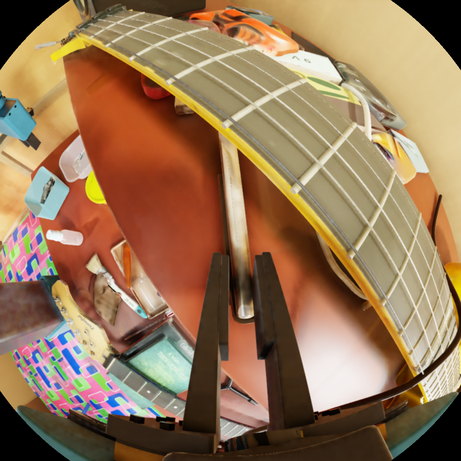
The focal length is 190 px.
hand lateral shift for the white cable seen at [368, 125] (cm):
9.7 to the right
the paint brush seen at [94, 262] horizontal side vs hand:
left
the black book seen at [159, 332] offset from the fingertips along pointing direction (cm):
7.6
the spot at [292, 88] distance (gripper tips) (cm):
8.3
the spot at [254, 188] offset from gripper (L/R) (cm):
0.9 to the right
